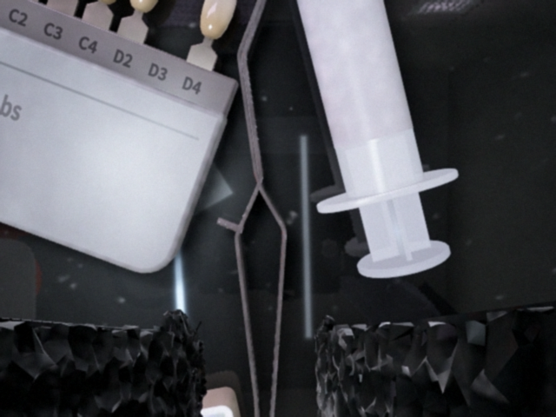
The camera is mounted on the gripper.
Need depth of point 64,38 from the camera.
=> 11.6 centimetres
So how far is the white syringe at 331,33 from the metal tweezers at 250,37?
=> 2.1 centimetres
what depth is the metal tweezers at 250,37 at
=> 11.6 centimetres
What's the length of the vector from point 64,38 to point 421,121?
=> 8.7 centimetres
What's farther from the viewpoint: point 43,375 or the white syringe at 331,33?
=> the white syringe at 331,33
